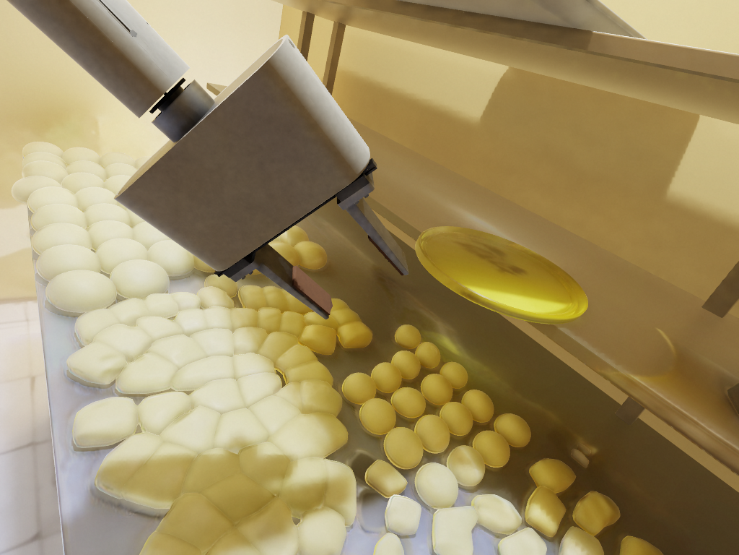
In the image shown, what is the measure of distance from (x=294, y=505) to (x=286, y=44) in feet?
1.313

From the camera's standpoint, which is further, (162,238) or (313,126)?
(162,238)

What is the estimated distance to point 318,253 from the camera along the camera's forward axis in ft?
2.769

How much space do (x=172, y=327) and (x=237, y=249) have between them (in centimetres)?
34.2

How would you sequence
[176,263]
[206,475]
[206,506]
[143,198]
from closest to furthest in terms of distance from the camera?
[143,198]
[206,506]
[206,475]
[176,263]

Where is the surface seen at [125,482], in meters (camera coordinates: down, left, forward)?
(0.193, 0.230, 0.376)

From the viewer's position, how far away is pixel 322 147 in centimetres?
23.8

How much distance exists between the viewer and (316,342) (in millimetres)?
621

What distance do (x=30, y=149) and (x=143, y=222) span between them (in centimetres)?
42.8

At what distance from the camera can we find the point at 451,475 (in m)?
0.469

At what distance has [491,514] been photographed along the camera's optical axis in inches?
17.62

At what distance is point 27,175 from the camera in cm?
82.2

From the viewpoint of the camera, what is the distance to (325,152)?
24.0 cm

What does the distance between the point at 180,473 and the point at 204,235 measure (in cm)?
26.2

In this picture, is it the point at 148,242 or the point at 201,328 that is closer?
the point at 201,328

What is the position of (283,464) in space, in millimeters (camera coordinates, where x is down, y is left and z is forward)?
(201, 92, 430)

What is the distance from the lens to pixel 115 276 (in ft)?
2.012
